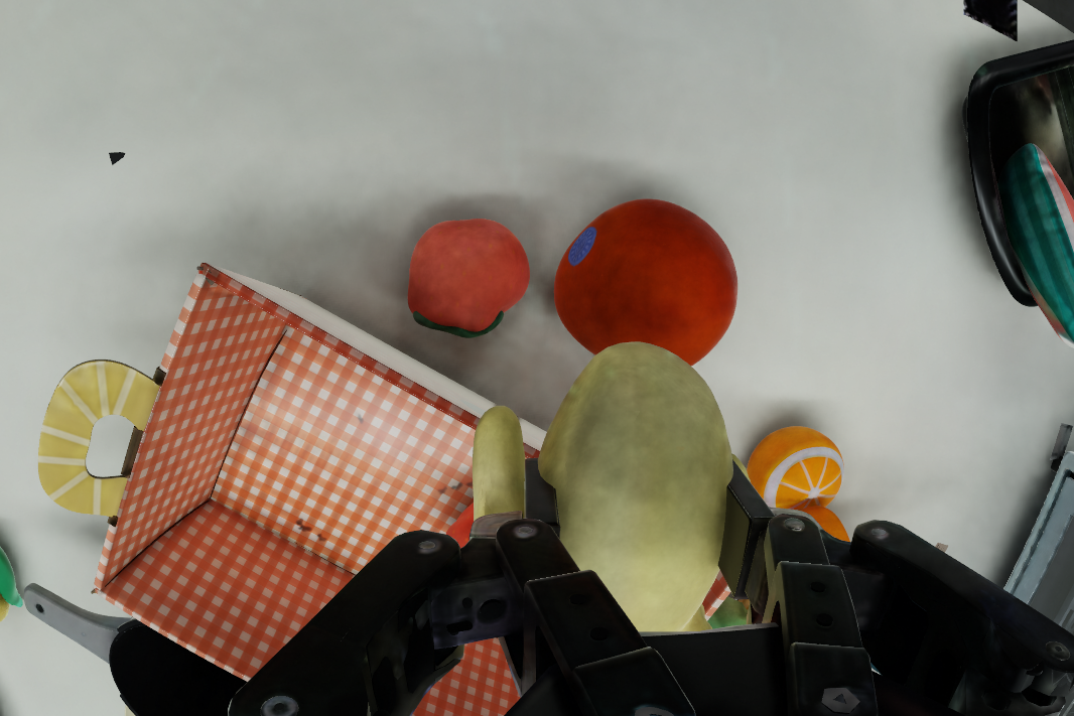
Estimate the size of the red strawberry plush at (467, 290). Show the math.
True size ~ 5.5 cm
Edge pixels: (464, 338), (473, 218)
Size in pixels = sqrt((473 - 464)**2 + (338 - 218)**2) = 120 px
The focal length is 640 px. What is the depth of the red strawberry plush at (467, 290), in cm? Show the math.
Depth = focal length * true size / size in pixels = 640 * 5.5 / 120 = 29.3 cm
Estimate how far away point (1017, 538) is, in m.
0.396
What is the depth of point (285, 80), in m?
0.283
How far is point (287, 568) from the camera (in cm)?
33.8
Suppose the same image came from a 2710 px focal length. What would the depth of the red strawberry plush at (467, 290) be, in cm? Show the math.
Depth = focal length * true size / size in pixels = 2710 * 5.5 / 120 = 124.2 cm
